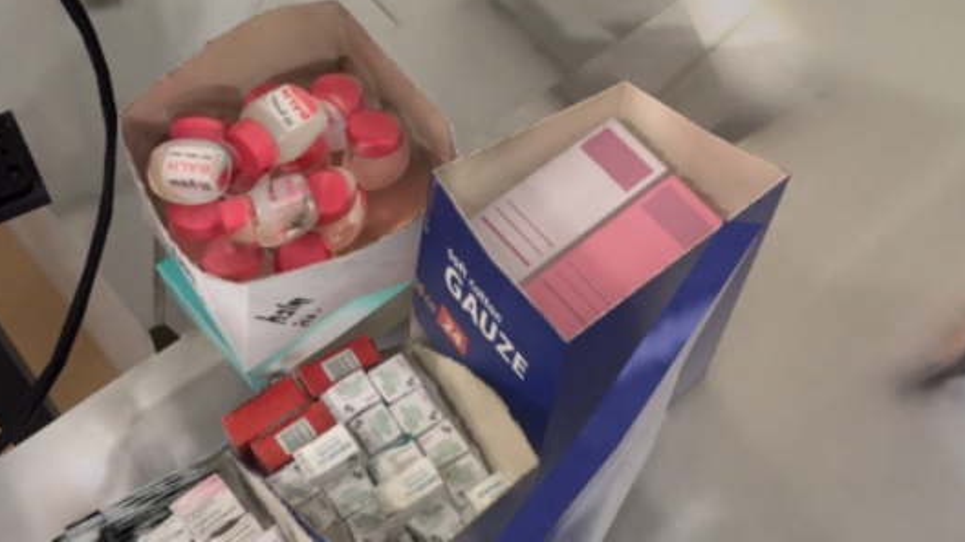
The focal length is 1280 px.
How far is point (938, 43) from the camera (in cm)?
105.0
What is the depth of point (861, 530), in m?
0.830
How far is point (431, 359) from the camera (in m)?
0.755
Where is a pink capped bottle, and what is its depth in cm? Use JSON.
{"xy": [286, 127], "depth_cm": 71.7}
